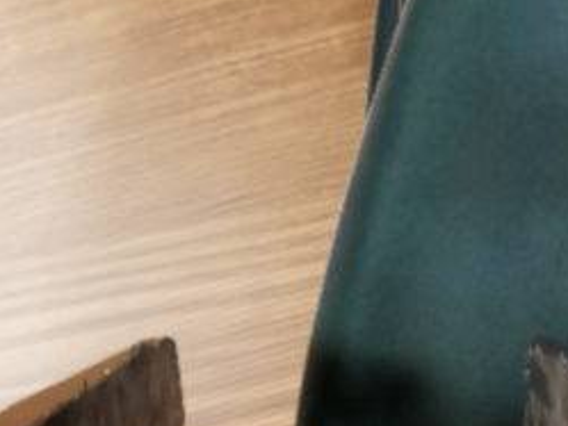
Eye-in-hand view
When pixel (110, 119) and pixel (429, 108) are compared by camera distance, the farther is pixel (110, 119).
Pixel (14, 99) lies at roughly 21.7 cm from the camera.
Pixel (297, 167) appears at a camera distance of 20.7 cm.
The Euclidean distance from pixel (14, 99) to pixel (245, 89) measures 6.2 cm.
